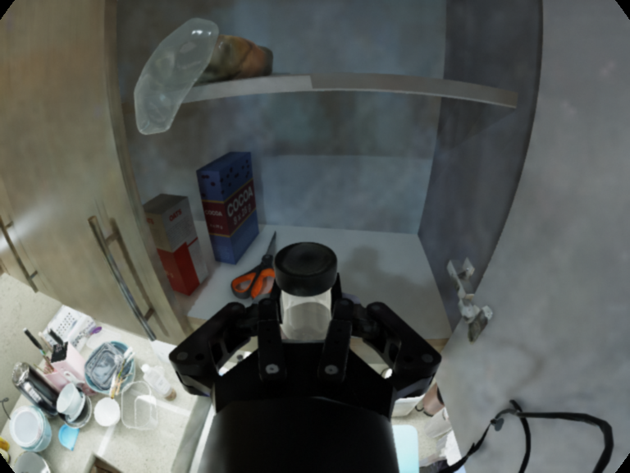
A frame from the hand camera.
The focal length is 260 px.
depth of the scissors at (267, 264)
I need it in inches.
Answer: 17.2
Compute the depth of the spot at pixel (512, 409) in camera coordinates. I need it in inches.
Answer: 6.1
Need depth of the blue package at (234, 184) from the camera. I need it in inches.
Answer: 16.1
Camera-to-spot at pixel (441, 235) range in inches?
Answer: 16.1
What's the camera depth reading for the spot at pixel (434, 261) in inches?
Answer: 17.1
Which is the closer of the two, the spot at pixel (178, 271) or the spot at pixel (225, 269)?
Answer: spot at pixel (178, 271)
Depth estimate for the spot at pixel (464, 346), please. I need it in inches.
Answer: 10.6
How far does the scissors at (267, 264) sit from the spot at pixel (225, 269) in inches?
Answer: 3.2
